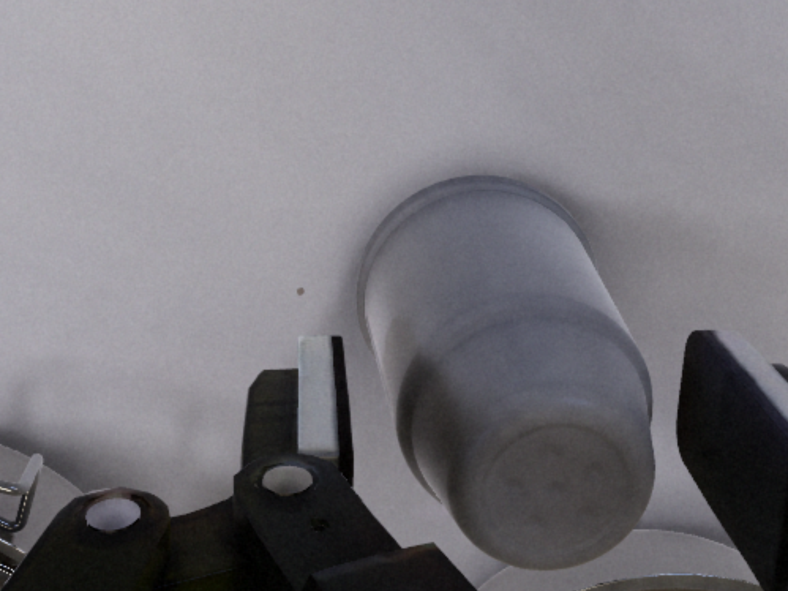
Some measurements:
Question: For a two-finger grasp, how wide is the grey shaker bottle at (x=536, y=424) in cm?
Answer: About 3.7 centimeters, judging by the image.

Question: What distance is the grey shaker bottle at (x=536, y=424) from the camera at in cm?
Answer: Approximately 14.3 centimeters.

